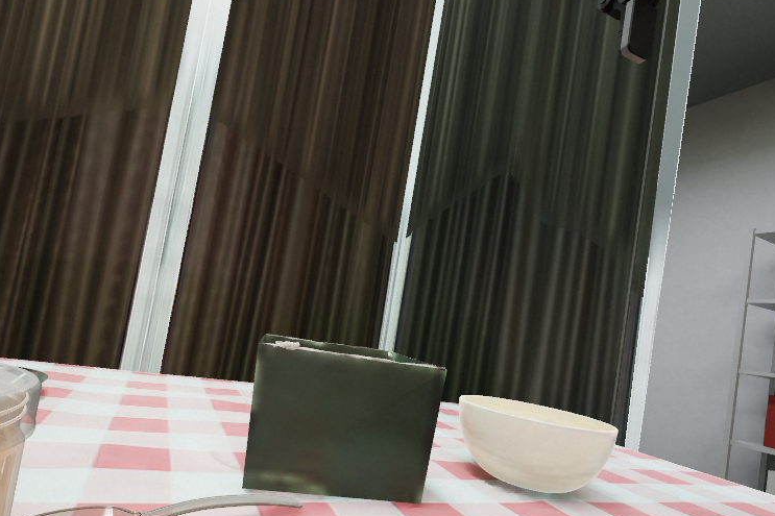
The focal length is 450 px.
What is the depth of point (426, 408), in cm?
26.5
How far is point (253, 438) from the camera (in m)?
0.246
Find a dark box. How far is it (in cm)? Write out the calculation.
Pixel: (347, 449)
Endpoints: (250, 410), (434, 431)
Span in the image = sqrt((434 - 250)^2 + (431 - 410)^2) = 185 px
Actual span: about 10.8 cm
Depth = focal length * actual span / span in the image = 450 * 10.8 / 185 = 26.3 cm
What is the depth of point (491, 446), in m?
0.322
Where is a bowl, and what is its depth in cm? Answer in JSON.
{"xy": [506, 447], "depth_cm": 31.3}
